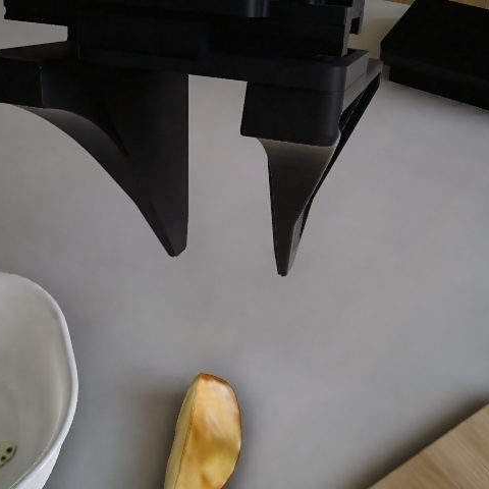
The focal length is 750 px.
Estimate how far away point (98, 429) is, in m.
0.309
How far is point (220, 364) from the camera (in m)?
0.327
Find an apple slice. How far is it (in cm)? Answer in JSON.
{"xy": [214, 428], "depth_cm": 29.2}
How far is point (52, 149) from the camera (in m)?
0.430
